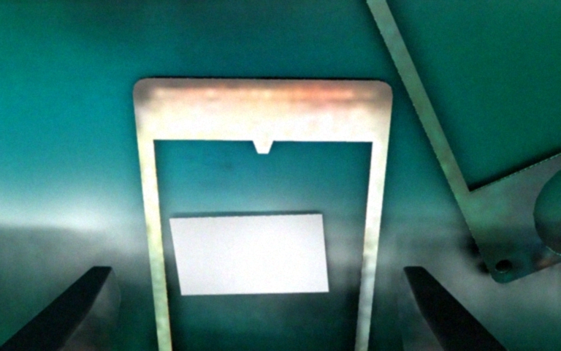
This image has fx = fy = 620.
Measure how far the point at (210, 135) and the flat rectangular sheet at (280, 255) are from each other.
3.1 cm.
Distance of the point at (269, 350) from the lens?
15.1 cm.
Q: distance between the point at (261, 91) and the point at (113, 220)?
4.4 cm.
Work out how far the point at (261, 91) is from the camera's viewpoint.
11.8 cm.
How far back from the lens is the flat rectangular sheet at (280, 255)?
13.5 cm.
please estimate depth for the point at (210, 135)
12.3 cm.
